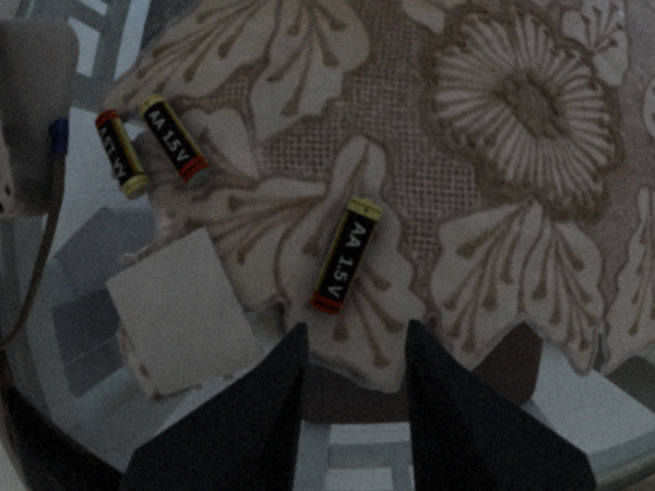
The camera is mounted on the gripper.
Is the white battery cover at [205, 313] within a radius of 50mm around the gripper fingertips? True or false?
False
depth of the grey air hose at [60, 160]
131mm
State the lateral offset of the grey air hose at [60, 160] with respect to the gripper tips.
Left: 161mm
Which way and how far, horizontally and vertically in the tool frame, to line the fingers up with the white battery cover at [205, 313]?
Left: 72mm; down: 17mm
